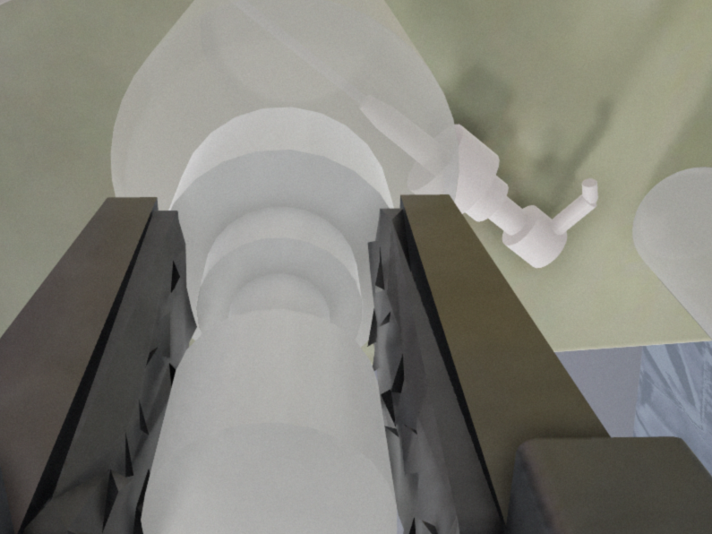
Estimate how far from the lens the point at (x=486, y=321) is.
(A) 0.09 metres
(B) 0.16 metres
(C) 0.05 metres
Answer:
C
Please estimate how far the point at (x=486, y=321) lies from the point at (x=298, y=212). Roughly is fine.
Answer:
0.03 metres
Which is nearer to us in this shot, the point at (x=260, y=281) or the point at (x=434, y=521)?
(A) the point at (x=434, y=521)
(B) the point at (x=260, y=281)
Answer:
A
